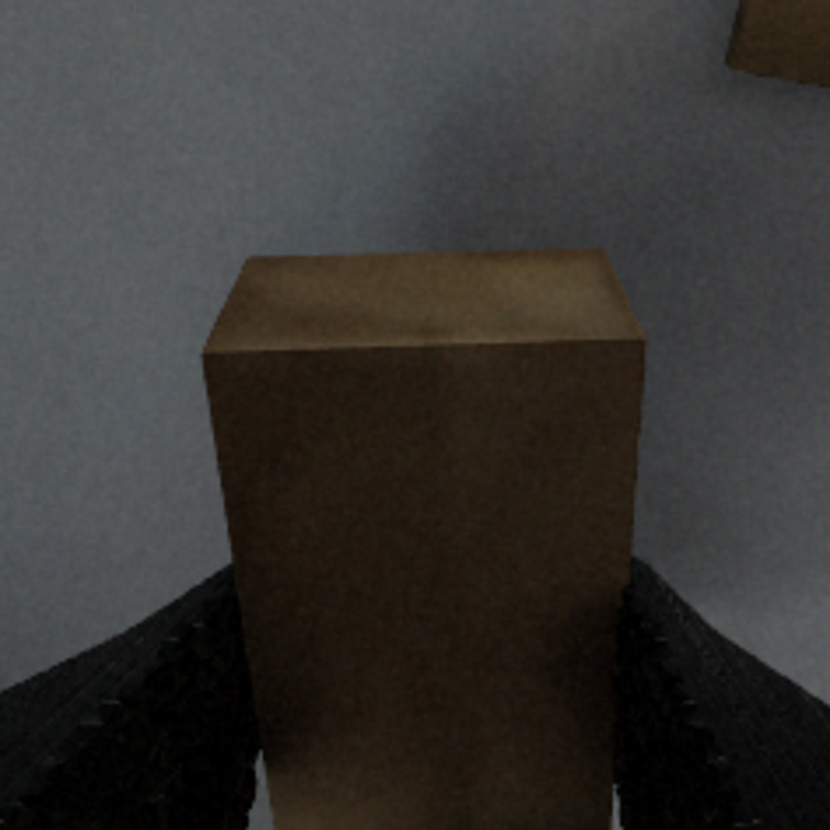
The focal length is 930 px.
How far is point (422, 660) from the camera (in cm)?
11.9
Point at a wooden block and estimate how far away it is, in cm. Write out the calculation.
Location: (436, 488)
Opposite edges: (238, 598), (623, 587)
Apparent size = √((623 − 238)² + (598 − 587)²) = 385 px
Actual size ≈ 4.7 cm
Depth = focal length × actual size ÷ apparent size = 930 × 4.7 ÷ 385 = 11.4 cm
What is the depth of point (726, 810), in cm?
7.0
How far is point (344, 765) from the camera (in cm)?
12.6
